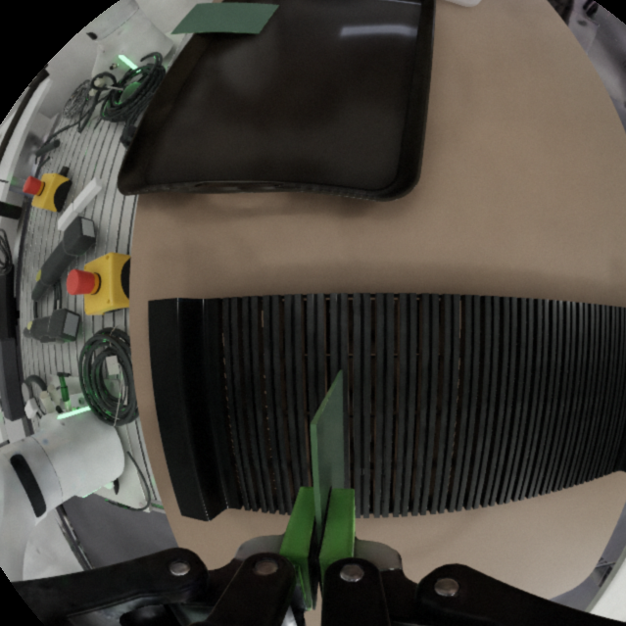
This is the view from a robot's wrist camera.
### What forward distance along the approach axis separates the fingertips from the black ridged rack at (553, 382)?
0.107 metres

### Say whether the black ridged rack at (553, 382) is left of the gripper. Answer yes or no.
No

### Tell me which way, left or right, the TCP should go for the dark serving tray at (231, 111).
Left

### What's the tool-frame vertical offset between the gripper's line and the black ridged rack at (553, 382)?
0.026 metres up

### How far must I push the gripper forward so the fingertips line up with the dark serving tray at (231, 111)?
0.111 metres

### Self-check: in my camera frame, up or down to aim at the dark serving tray at (231, 111)?
Up

